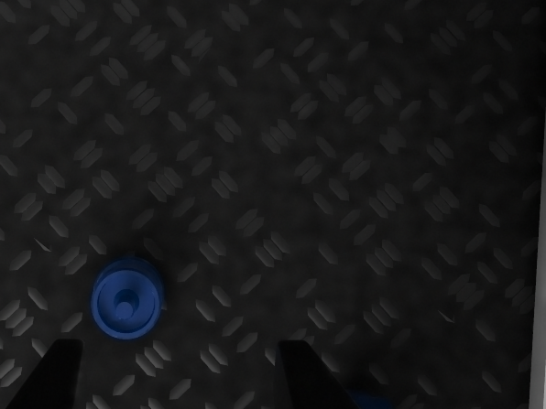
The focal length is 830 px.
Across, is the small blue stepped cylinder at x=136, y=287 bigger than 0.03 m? No.
